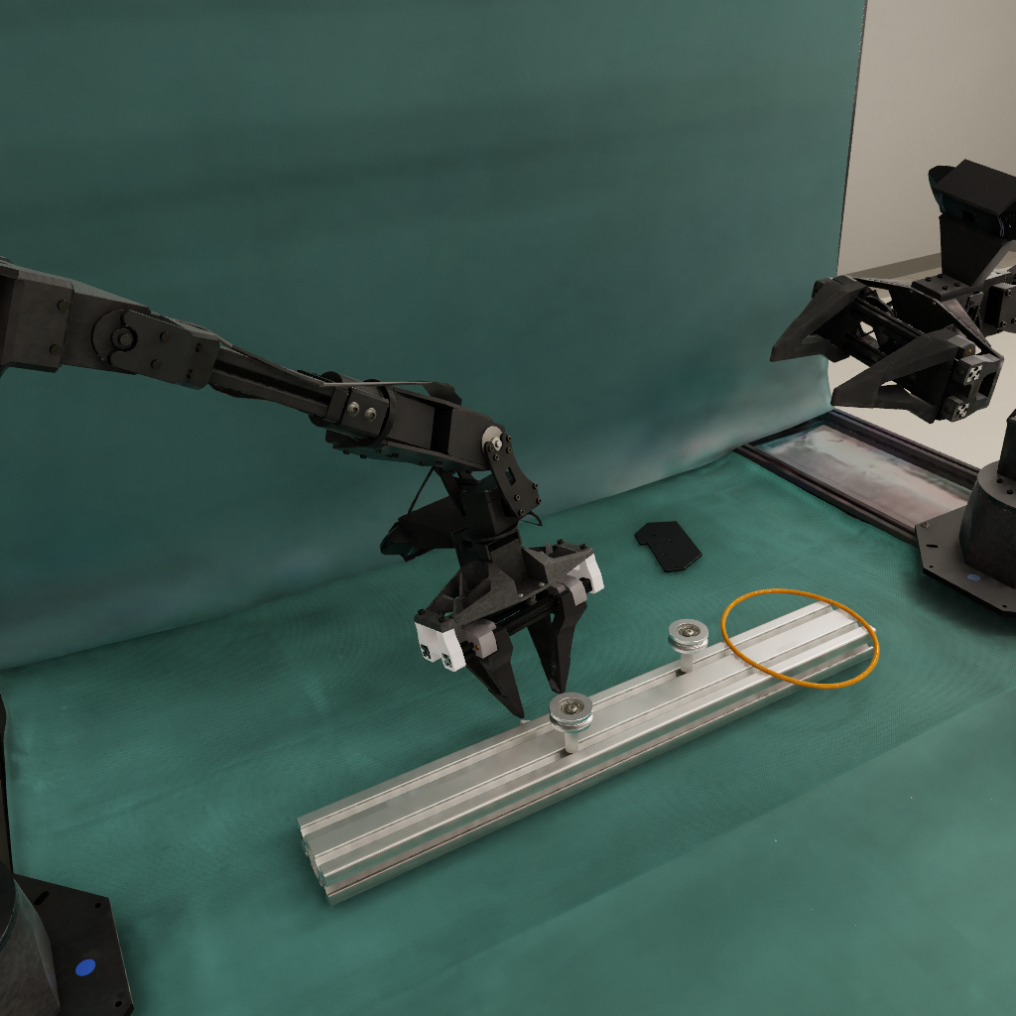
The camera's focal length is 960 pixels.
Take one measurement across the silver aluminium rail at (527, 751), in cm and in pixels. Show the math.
Physical size ≈ 37.7 cm
Edge pixels: (305, 855), (737, 655)
Size in the image = √((737 - 305)² + (855 - 655)²) = 476 px
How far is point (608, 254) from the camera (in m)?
1.03
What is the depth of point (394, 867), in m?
0.65
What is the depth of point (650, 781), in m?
0.72
